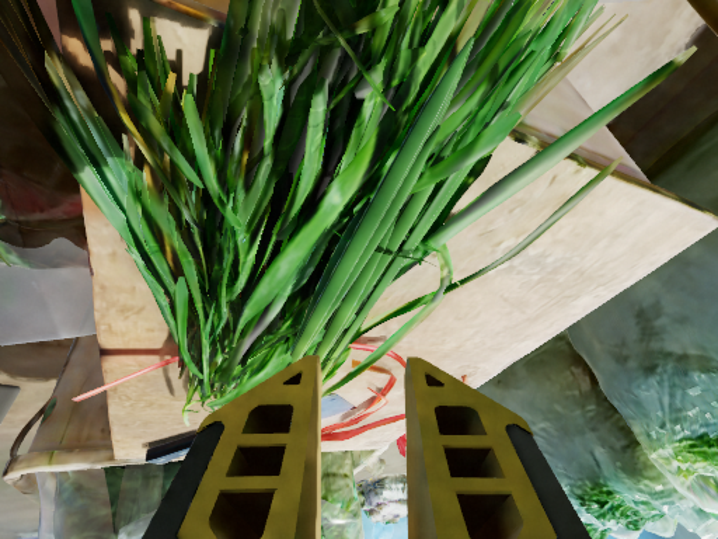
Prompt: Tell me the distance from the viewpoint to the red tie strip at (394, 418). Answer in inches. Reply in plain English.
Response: 21.5in from the camera.

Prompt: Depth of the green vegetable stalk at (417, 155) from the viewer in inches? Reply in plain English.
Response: The camera is 5.5in from the green vegetable stalk at (417, 155).

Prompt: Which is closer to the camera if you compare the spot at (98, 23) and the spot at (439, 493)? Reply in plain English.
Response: Going with the spot at (439, 493).

